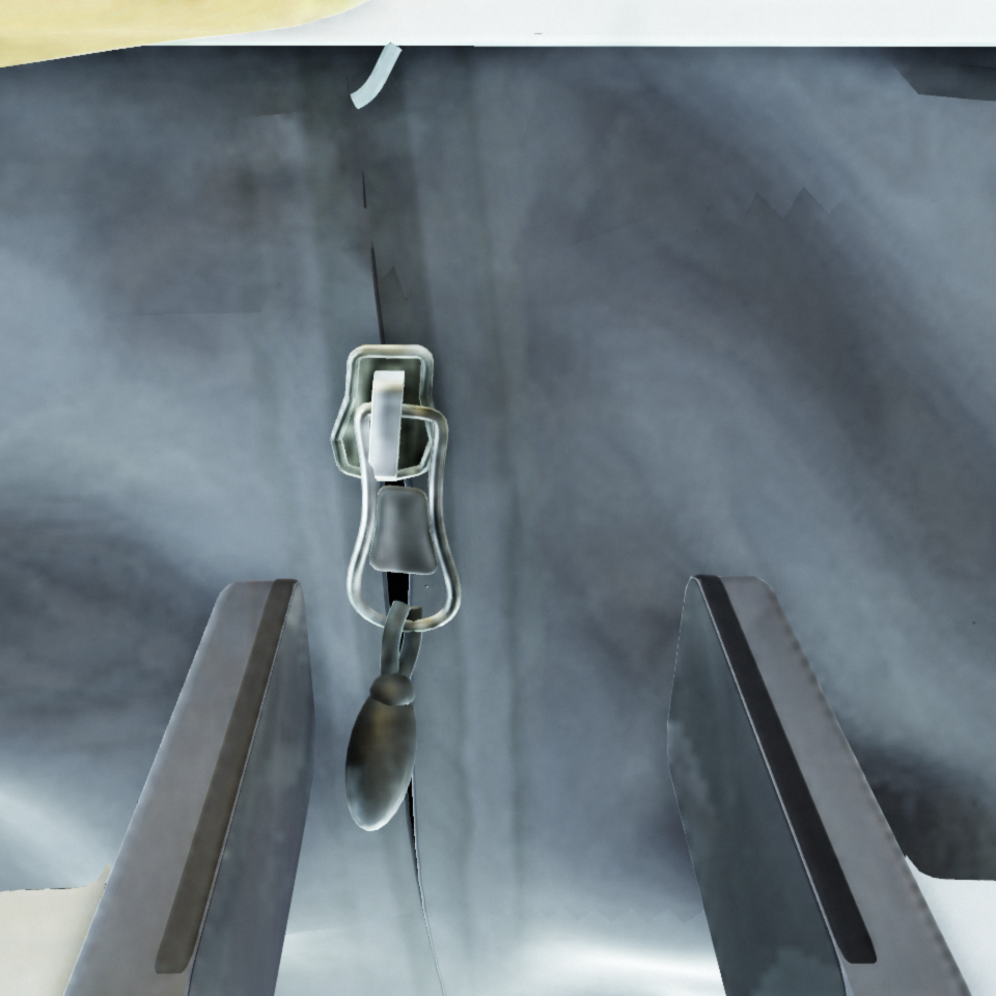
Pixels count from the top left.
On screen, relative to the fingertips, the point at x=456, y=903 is lower.
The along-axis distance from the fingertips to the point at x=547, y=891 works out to 1.5 cm.
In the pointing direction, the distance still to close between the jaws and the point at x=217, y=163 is 2.1 cm.
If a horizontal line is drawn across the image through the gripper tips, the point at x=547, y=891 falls below it.
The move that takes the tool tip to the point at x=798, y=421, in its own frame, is 3.2 cm right, 1.2 cm up and 2.4 cm forward.
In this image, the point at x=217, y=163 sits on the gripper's left.
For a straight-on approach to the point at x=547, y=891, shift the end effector 0.9 cm right and 5.3 cm down.
